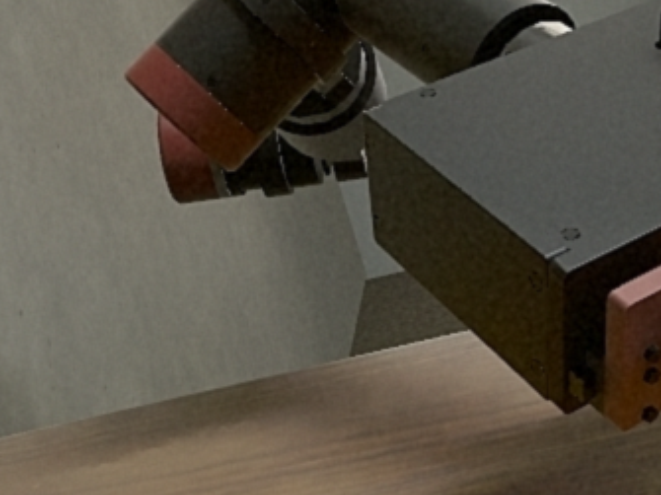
1. Of the two, the surface at (440, 68) and the surface at (221, 231), which is closest to the camera?
The surface at (440, 68)
2. Of the two, the surface at (46, 361) and the surface at (448, 448), which is closest to the camera?
The surface at (448, 448)
3. Of the two, the surface at (129, 121) and the surface at (247, 330), which is closest to the camera?
The surface at (129, 121)
4. I'd like the distance from the camera to the surface at (239, 322). (Unit: centimeters)
203 cm
5. Quick check: how far is the surface at (448, 448) from the surface at (239, 322), in centimeters?
162 cm
6. Measure the straight-line distance from the surface at (440, 68) to the surface at (247, 330). (Unit: centimeters)
169 cm
